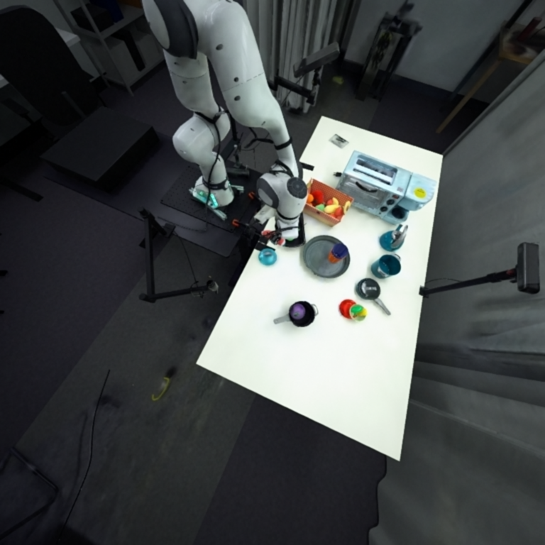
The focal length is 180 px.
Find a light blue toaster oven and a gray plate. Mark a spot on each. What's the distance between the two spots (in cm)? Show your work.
Light blue toaster oven: pixel (421, 189), depth ≈ 90.2 cm
Gray plate: pixel (321, 250), depth ≈ 99.2 cm
Offset in the image plane ≈ 56.5 cm
Depth offset = 99.2 − 90.2 = 9.0 cm
Distance = √(offset in the image plane² + depth offset²) = √(56.5² + 9.0²) = 57.2 cm
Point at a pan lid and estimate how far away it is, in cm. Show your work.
Location: (371, 287)
Edges: (358, 289), (380, 289)
Apparent size = 380 − 358 = 22 px
Actual size ≈ 10.9 cm
Depth = focal length × actual size / apparent size = 180 × 10.9 / 22 = 89.2 cm
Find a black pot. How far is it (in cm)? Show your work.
Location: (309, 316)
Edges: (295, 301), (295, 325)
Apparent size = 325 − 301 = 24 px
Actual size ≈ 11.7 cm
Depth = focal length × actual size / apparent size = 180 × 11.7 / 24 = 87.8 cm
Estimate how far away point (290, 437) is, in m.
1.352
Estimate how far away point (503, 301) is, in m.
1.008
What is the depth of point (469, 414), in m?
0.991
